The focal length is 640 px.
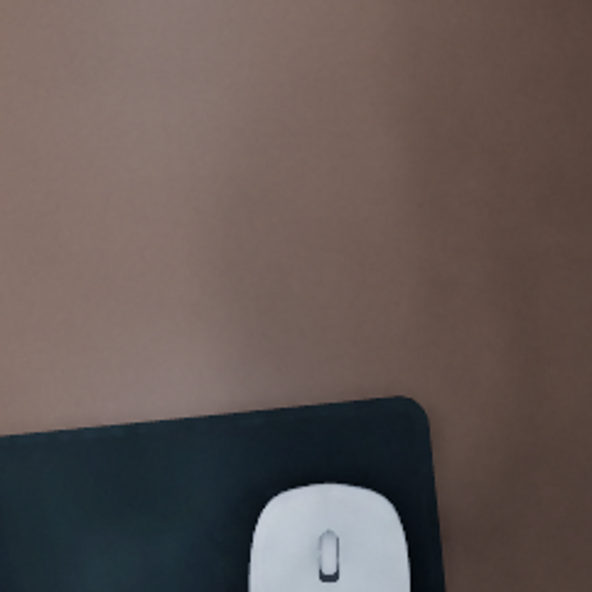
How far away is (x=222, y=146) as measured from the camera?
0.870 feet

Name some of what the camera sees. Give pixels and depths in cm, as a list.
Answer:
- white computer mouse [325, 539]: 20.7 cm

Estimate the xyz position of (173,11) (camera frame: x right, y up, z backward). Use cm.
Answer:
(-6.2, 13.6, -28.4)

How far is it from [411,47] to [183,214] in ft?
0.39

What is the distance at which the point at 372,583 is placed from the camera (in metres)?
0.20

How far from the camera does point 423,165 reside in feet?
0.82

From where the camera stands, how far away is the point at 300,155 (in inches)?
10.19

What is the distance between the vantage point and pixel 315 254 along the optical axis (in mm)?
250

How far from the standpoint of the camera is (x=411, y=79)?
0.847 ft

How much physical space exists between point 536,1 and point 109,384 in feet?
0.82

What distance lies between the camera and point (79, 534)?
243mm

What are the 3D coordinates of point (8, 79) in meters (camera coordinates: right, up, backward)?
(-0.147, 0.111, -0.293)

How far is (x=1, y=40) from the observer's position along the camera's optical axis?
299mm
